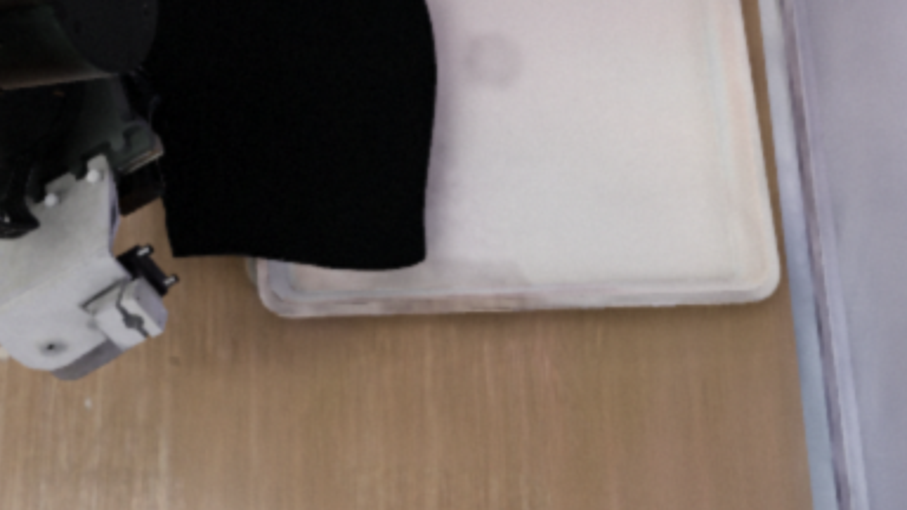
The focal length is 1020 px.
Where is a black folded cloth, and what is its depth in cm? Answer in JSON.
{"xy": [249, 100], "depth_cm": 53.7}
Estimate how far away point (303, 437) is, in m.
0.543
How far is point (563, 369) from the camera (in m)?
0.569
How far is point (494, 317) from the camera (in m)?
0.573
